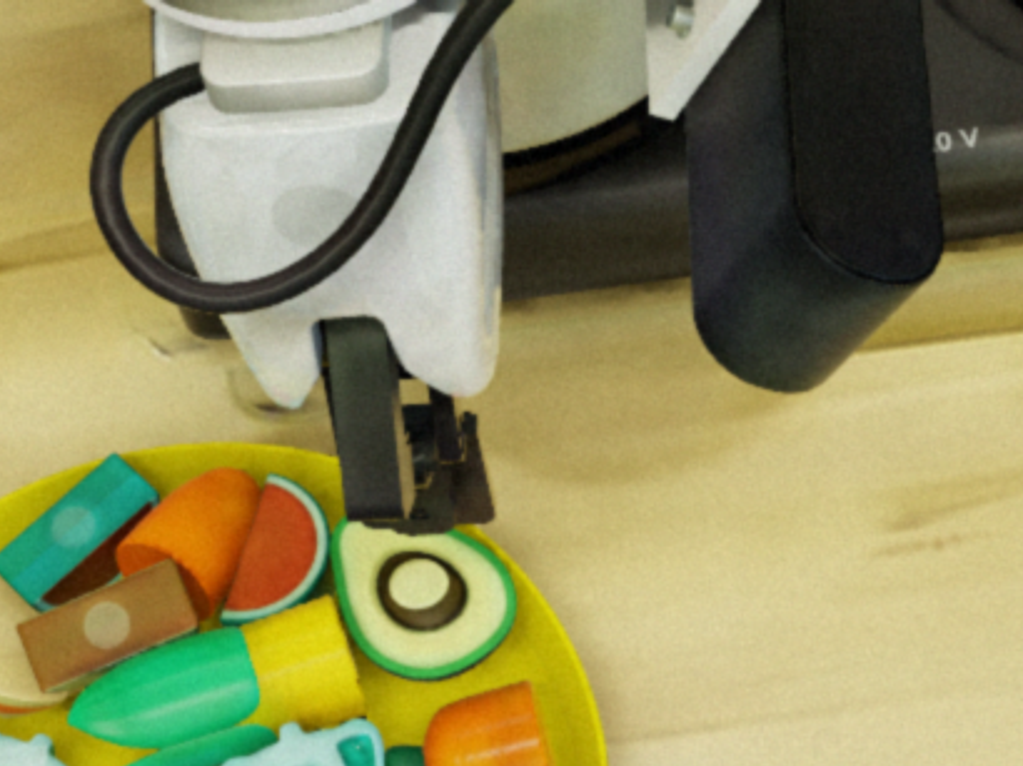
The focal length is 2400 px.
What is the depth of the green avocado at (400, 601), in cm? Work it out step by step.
Actual size ≈ 5.3 cm
Edge pixels: (337, 594), (516, 614)
Size in the image = √((516 - 337)² + (614 - 594)²) = 180 px
Distance from the camera = focal length · actual size / size in the image = 2400 · 5.3 / 180 = 70.7 cm
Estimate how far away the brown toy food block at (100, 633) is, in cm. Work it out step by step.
Actual size ≈ 5.0 cm
Edge pixels: (30, 664), (189, 595)
Size in the image = √((189 - 30)² + (664 - 595)²) = 173 px
Distance from the camera = focal length · actual size / size in the image = 2400 · 5.0 / 173 = 69.4 cm
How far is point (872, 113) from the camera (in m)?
0.408
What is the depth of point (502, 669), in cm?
71.4
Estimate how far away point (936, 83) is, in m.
0.726
